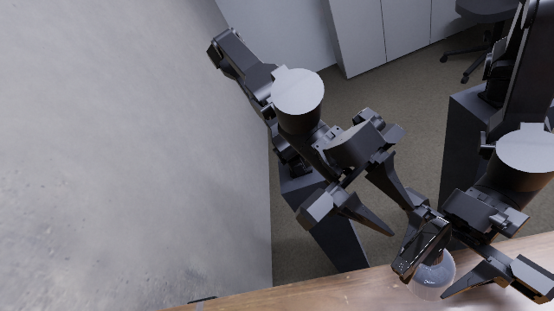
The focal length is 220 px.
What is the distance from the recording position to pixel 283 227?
60.73 inches

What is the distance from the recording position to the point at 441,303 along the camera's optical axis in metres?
0.338

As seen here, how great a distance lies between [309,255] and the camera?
134.5 cm

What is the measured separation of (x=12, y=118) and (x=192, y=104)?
73.4 cm

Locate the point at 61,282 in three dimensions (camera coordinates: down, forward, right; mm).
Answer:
(268, 472, -454)

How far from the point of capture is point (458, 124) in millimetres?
601

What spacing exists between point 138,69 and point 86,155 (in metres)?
0.455

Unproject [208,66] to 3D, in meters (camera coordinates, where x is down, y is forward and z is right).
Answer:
(-0.618, 1.542, -0.475)

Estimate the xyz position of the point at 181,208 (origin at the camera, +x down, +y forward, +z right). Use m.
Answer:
(0.204, 0.858, -0.367)

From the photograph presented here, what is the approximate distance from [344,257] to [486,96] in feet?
2.412

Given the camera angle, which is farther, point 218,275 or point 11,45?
point 218,275

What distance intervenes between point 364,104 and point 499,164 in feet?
6.264

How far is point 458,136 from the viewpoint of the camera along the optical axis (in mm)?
622

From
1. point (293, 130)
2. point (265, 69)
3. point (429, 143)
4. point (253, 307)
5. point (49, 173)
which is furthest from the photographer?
point (429, 143)

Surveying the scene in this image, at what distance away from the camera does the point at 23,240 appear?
0.441 m

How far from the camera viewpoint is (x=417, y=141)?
155.0cm

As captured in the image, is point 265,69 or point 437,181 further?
point 437,181

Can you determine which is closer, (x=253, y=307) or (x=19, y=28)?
(x=253, y=307)

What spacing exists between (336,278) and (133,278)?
1.790 ft

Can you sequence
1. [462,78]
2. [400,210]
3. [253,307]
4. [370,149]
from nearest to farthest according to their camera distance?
[370,149] < [253,307] < [400,210] < [462,78]

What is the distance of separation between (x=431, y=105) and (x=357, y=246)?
55.25 inches

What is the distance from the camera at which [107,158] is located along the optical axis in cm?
65.6

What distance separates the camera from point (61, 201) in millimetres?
519
